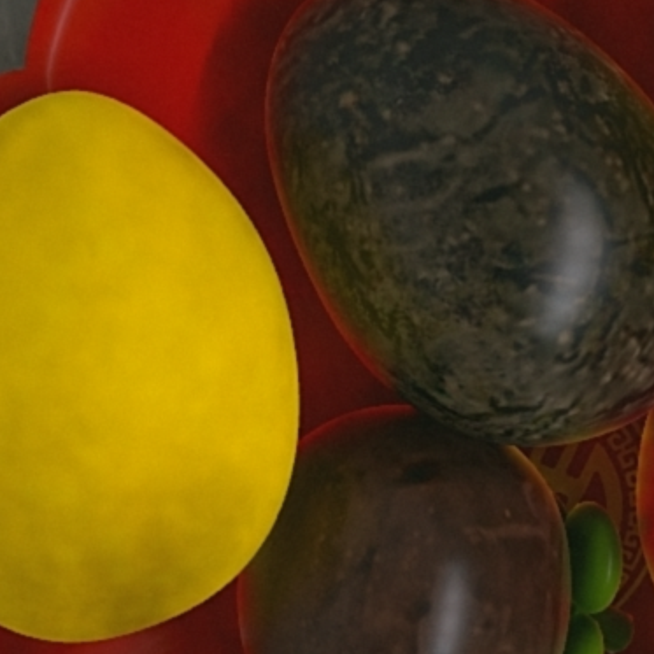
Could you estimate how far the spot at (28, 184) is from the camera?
roughly 14 cm
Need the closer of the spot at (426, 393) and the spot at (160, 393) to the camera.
the spot at (160, 393)
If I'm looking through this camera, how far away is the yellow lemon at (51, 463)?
roughly 13 cm
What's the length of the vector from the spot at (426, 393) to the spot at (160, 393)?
roughly 4 cm
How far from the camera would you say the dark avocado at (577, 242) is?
roughly 14 cm
